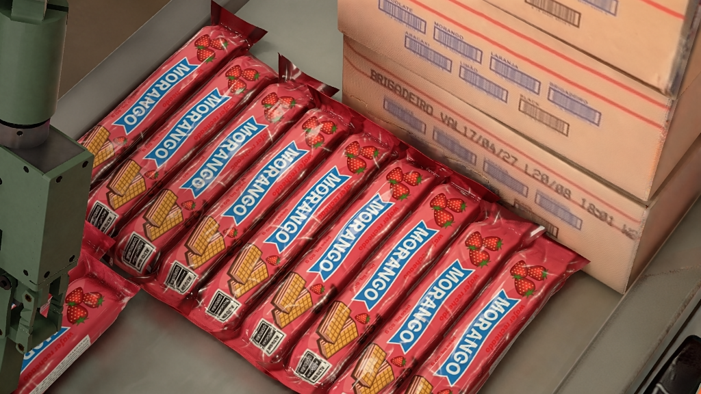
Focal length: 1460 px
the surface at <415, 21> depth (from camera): 1.067 metres
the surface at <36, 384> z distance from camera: 1.053 metres
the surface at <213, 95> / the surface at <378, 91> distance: 0.142 metres
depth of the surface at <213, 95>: 1.206 metres
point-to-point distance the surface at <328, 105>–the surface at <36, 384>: 0.334 metres
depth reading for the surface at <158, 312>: 1.116 metres
